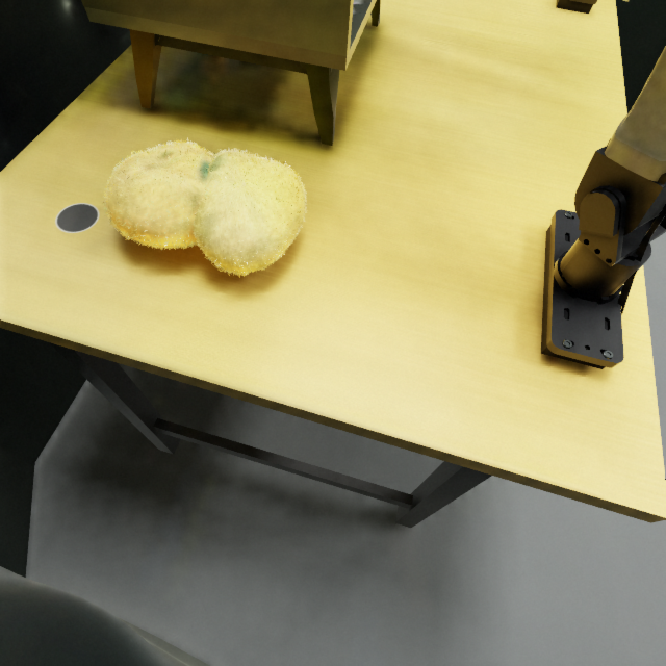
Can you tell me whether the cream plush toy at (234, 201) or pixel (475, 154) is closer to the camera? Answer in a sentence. I'd say the cream plush toy at (234, 201).
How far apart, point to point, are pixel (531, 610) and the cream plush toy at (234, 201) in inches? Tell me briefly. 42.6 in
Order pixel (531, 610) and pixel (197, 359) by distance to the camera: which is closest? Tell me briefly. Looks like pixel (197, 359).
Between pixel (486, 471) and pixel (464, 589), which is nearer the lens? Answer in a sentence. That would be pixel (486, 471).
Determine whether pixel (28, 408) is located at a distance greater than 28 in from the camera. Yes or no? Yes.
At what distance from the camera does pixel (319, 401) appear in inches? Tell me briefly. 16.6 in.
